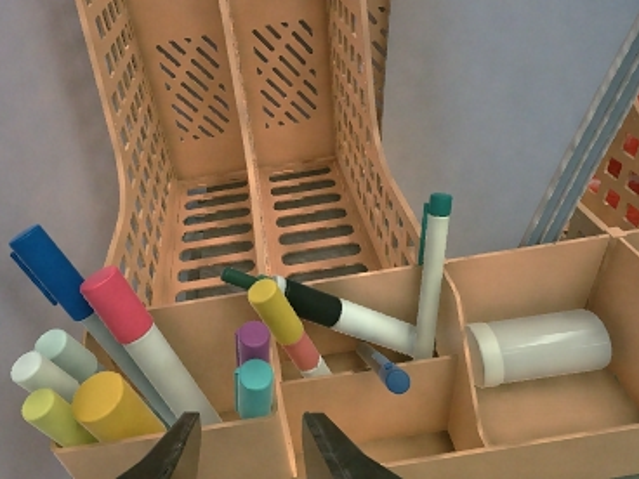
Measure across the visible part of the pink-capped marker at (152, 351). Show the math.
Real size ≈ 1.5 cm
Opposite edges: (137, 364), (166, 341)
Size in the image = √((166 - 137)² + (364 - 341)²) = 37 px
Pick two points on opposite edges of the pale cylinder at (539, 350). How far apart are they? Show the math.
Real size ≈ 2.8 cm
Opposite edges: (534, 316), (544, 376)
Size in the image = √((544 - 534)² + (376 - 316)²) = 61 px
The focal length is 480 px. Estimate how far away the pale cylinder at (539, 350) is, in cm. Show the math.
Distance = focal length · real size / size in the image = 480 · 2.8 / 61 = 22.0 cm
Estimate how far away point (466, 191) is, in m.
0.277
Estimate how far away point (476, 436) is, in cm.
20.2
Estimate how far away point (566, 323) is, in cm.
22.5
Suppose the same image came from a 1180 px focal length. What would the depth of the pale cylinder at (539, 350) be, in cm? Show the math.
Distance = focal length · real size / size in the image = 1180 · 2.8 / 61 = 54.2 cm
